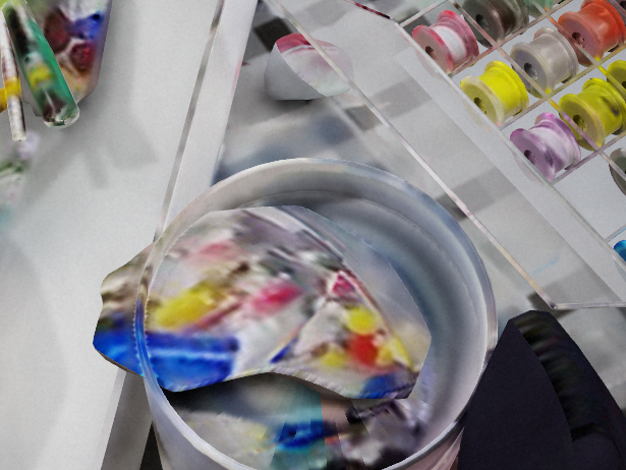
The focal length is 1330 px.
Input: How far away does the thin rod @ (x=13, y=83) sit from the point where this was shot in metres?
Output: 0.393 m
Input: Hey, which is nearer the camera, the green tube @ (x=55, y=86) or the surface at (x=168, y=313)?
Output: the surface at (x=168, y=313)
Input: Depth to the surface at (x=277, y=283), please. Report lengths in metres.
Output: 0.303 m
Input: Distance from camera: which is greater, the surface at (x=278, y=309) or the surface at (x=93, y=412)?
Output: the surface at (x=93, y=412)
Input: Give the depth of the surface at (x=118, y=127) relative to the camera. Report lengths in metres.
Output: 0.413 m
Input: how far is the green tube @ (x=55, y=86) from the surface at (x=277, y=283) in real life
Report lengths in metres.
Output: 0.123 m
